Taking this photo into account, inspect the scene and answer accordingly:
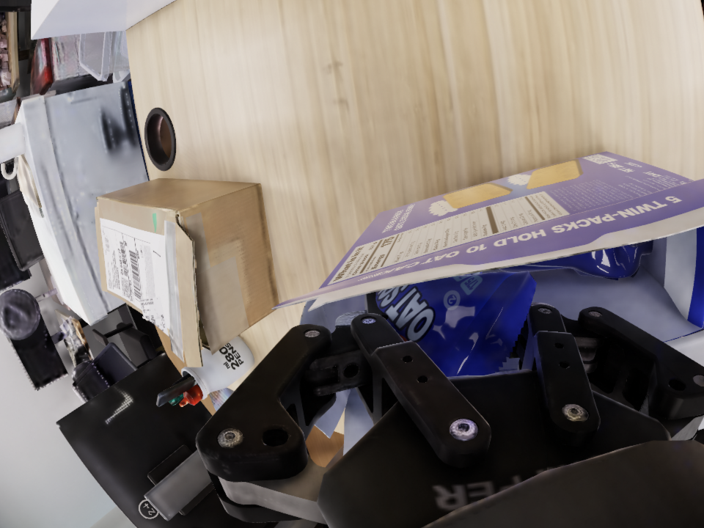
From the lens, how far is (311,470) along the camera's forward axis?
74 millimetres

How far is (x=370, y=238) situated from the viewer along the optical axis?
211 mm

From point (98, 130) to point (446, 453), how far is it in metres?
0.867

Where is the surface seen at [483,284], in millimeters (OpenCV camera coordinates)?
(43, 7, 119)

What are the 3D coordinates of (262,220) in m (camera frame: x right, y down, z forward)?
(-0.100, -0.048, 0.413)

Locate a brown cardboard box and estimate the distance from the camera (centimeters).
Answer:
[186,296], 33.4 centimeters

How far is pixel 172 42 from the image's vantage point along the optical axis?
1.295ft

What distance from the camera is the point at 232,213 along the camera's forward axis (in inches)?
14.77

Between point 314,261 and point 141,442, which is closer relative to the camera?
point 314,261

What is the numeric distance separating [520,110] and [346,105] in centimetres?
14.8

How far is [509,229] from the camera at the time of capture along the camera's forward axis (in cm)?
13.2

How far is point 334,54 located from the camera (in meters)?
0.295

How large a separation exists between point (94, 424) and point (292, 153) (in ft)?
2.394

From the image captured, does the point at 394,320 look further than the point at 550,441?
Yes

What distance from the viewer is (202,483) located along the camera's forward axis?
639 mm

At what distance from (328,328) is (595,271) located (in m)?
0.160

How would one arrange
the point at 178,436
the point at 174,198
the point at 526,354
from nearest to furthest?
the point at 526,354 < the point at 174,198 < the point at 178,436

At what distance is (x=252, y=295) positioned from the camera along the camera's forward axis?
0.422 meters
